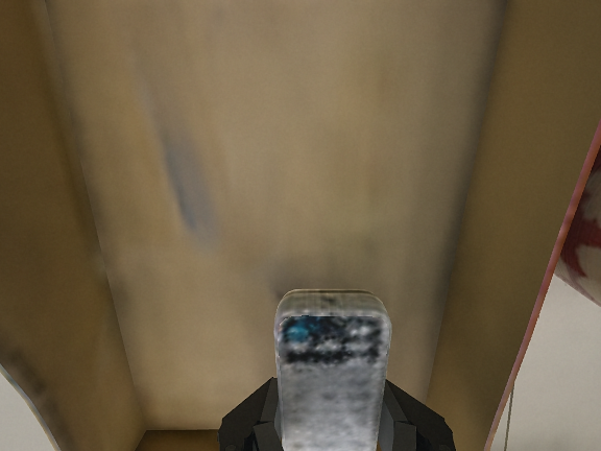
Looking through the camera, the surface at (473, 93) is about 13.5 centimetres away.
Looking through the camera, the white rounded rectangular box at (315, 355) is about 12.1 centimetres away.
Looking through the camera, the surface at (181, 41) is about 13.2 centimetres away.
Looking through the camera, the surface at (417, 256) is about 16.7 centimetres away.
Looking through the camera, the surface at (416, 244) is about 16.4 centimetres away.
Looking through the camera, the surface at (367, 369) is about 12.3 centimetres away.
